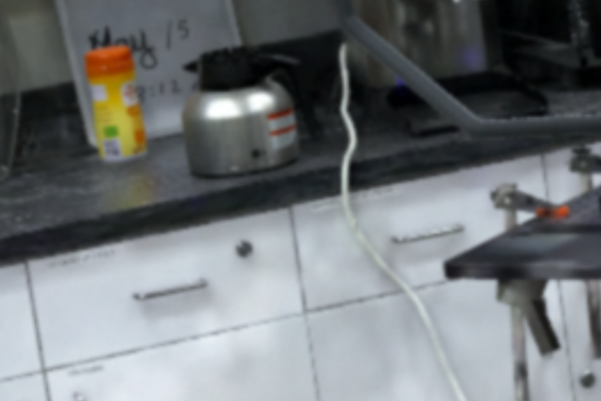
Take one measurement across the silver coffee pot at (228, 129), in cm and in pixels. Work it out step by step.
True span ≈ 19.1 cm
Edges: (181, 120), (311, 101)
Span in pixels = √((311 − 181)² + (120 − 101)²) = 131 px
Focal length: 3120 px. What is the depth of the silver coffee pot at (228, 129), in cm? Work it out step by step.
Distance = focal length × true span ÷ span in pixels = 3120 × 19.1 ÷ 131 = 454.9 cm
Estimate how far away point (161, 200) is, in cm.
438.8
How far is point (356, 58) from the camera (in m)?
4.87
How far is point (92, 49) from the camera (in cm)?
487.5
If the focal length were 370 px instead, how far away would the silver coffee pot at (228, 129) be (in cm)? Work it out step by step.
Distance = focal length × true span ÷ span in pixels = 370 × 19.1 ÷ 131 = 53.9 cm
